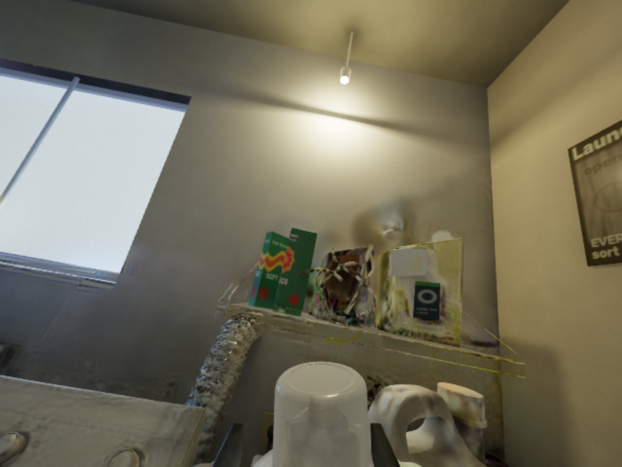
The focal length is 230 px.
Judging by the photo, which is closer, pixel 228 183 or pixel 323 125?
pixel 228 183

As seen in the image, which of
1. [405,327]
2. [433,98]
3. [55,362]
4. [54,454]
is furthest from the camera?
[433,98]

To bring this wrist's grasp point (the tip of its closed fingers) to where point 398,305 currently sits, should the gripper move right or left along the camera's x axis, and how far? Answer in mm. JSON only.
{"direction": "right", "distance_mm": 258}

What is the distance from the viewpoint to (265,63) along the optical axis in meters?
1.101

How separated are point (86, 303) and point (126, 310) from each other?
133mm

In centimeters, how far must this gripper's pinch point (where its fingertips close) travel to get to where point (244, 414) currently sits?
72.3

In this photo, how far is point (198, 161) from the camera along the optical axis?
92.9 cm

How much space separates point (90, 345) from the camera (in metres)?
0.721

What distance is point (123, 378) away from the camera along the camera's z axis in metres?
0.705

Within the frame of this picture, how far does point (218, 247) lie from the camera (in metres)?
0.839

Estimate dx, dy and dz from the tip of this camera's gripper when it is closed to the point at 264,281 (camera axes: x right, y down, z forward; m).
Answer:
(-0.127, 0.005, 0.493)

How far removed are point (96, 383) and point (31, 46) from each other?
1.439m

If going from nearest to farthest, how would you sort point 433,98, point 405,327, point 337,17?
point 405,327 < point 337,17 < point 433,98

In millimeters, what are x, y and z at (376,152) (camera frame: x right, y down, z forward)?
(288, -356, 1013)

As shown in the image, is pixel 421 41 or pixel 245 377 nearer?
pixel 245 377

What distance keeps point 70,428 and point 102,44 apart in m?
1.465

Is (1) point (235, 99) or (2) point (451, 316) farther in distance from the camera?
(1) point (235, 99)

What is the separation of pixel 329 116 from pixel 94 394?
3.766 feet

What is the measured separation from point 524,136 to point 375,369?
3.426 ft

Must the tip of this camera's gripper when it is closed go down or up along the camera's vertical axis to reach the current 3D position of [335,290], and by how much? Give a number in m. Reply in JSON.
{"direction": "down", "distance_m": 0.033}

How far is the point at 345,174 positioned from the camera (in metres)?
0.968

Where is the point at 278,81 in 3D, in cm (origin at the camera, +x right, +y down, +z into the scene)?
(-15.2, -70.9, 107.7)

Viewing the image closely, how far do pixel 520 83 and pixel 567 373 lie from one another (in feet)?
3.569

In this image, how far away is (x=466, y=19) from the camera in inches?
36.76

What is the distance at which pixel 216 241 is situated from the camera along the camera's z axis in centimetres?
84.5

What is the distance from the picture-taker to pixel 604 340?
1.848ft

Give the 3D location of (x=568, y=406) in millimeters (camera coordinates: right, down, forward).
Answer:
(673, 451, 605)
